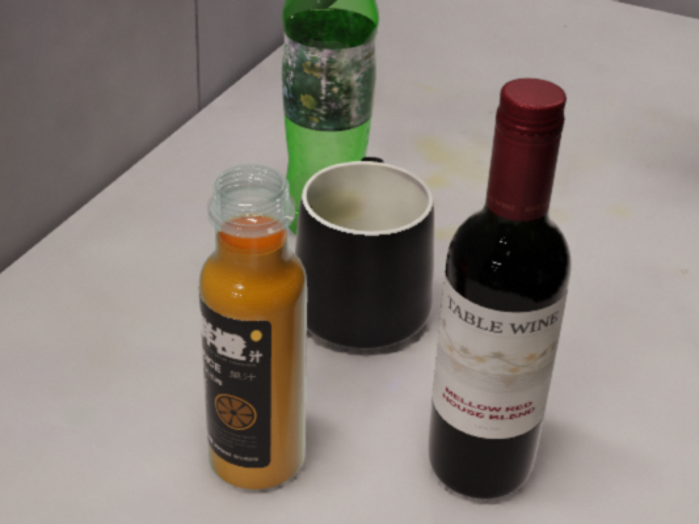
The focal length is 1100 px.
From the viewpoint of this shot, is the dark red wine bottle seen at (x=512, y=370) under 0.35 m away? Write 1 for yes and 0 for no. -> 0
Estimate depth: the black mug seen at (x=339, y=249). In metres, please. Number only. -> 0.653
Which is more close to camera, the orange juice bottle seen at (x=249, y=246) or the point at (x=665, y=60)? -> orange juice bottle seen at (x=249, y=246)
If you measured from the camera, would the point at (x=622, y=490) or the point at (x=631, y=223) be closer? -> point at (x=622, y=490)
